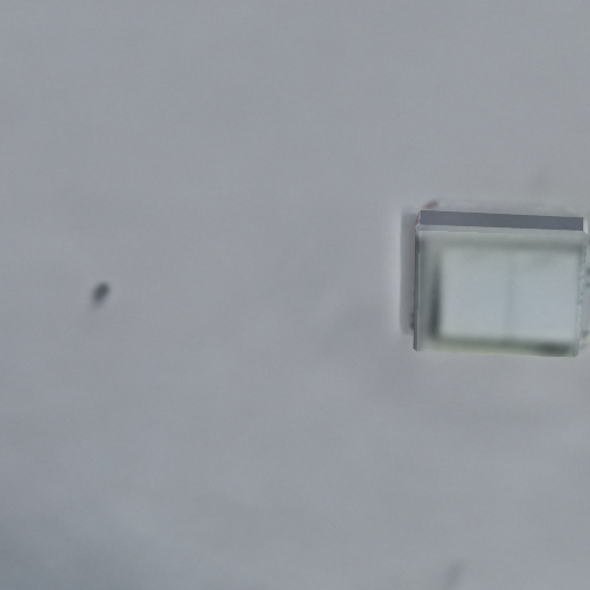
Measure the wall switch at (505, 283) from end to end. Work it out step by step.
Real size ≈ 8.3 cm
Edge pixels: (415, 280), (583, 287)
Size in the image = √((583 - 415)² + (287 - 280)²) = 168 px
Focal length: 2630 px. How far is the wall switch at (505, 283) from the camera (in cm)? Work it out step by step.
Distance = focal length · real size / size in the image = 2630 · 8.3 / 168 = 129.9 cm
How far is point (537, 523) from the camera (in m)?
1.427
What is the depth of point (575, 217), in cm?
128.4
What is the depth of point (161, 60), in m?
1.238
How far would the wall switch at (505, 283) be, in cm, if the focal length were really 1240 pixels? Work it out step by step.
Distance = focal length · real size / size in the image = 1240 · 8.3 / 168 = 61.3 cm
